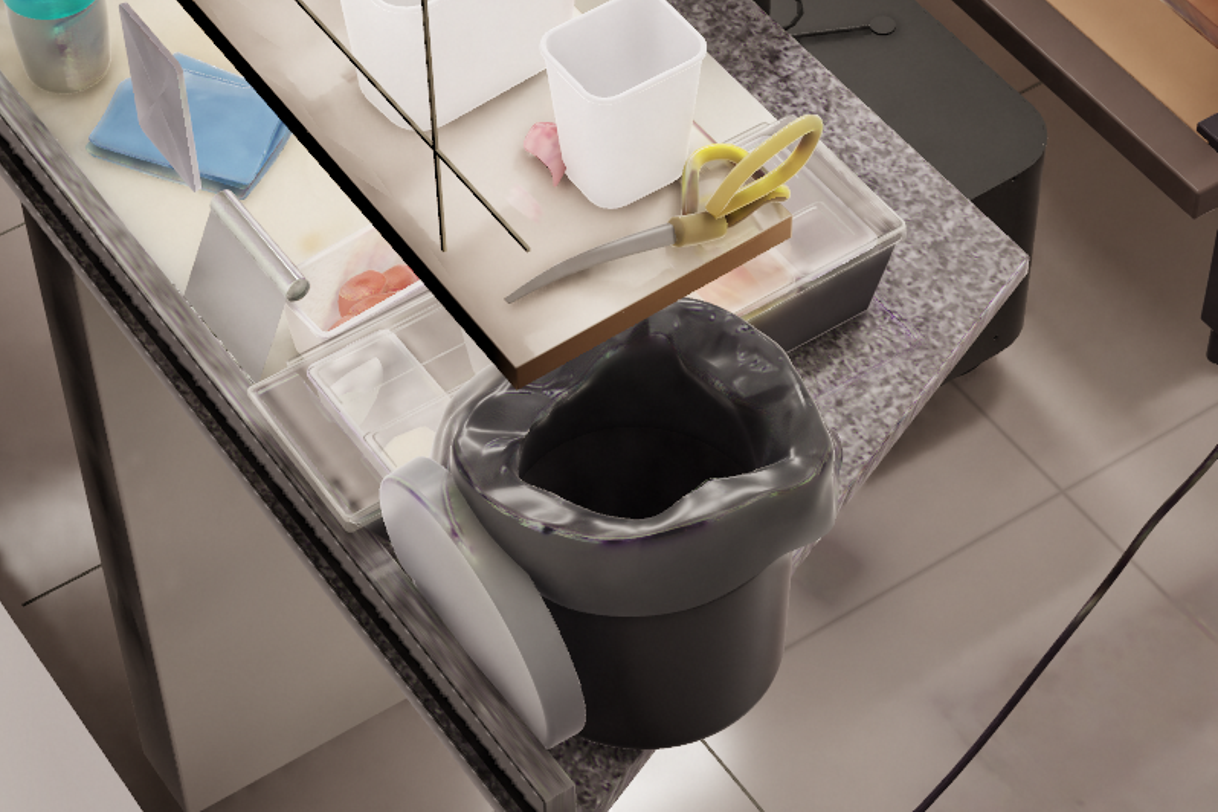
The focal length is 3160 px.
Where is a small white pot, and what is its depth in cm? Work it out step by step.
Position in the image: (599, 81)
Endpoints: (554, 113), (697, 84)
Size in pixels = √((697 − 554)² + (113 − 84)²) = 146 px
Actual size ≈ 8.5 cm
Depth = focal length × actual size / size in pixels = 3160 × 8.5 / 146 = 184.0 cm
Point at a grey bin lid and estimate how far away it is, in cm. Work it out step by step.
Position in the image: (550, 699)
Endpoints: (390, 473), (582, 726)
Size in pixels = √((582 − 390)² + (726 − 473)²) = 318 px
Actual size ≈ 21.4 cm
Depth = focal length × actual size / size in pixels = 3160 × 21.4 / 318 = 212.7 cm
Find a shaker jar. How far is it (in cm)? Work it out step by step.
Position in the image: (86, 54)
Endpoints: (18, 52), (109, 36)
Size in pixels = √((109 − 18)² + (52 − 36)²) = 92 px
Actual size ≈ 7.7 cm
Depth = focal length × actual size / size in pixels = 3160 × 7.7 / 92 = 264.5 cm
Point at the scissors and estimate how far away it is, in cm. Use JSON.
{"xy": [707, 225], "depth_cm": 179.8}
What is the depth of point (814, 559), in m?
3.456
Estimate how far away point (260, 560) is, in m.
3.058
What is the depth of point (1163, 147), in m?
3.290
